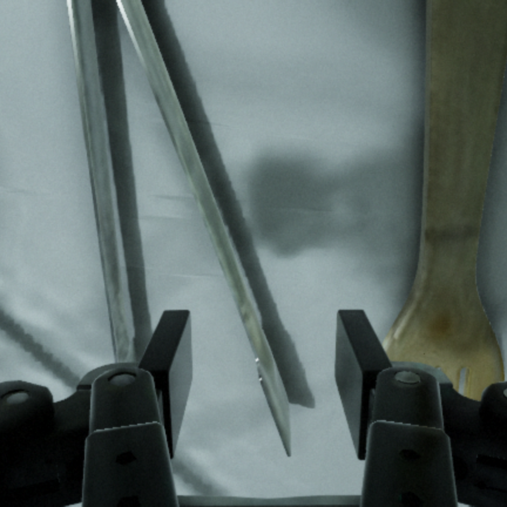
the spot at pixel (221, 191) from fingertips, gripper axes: Left by 1 inch, up by 1 inch, forward by 3 inches.
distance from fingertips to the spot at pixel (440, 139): 4 inches.
